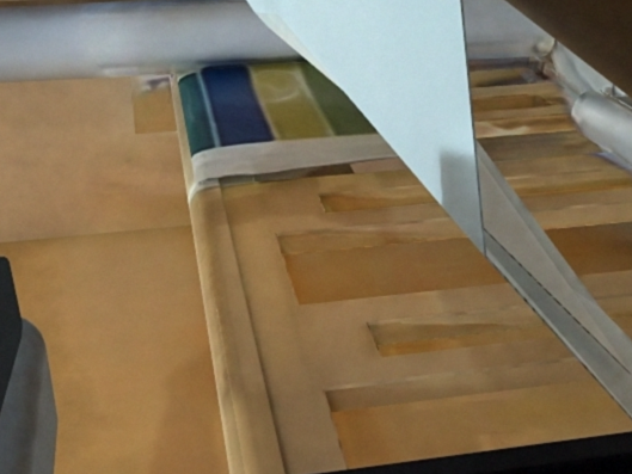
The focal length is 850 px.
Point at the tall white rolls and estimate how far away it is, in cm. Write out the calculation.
Position in the image: (151, 45)
Edge pixels: (106, 2), (109, 77)
Apparent size = sqrt((109 - 106)^2 + (77 - 2)^2) = 75 px
Physical size: about 15.2 cm
Depth = focal length * physical size / apparent size = 850 * 15.2 / 75 = 172.3 cm
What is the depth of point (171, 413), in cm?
158.8
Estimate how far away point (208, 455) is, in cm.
150.0
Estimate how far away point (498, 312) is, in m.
1.072
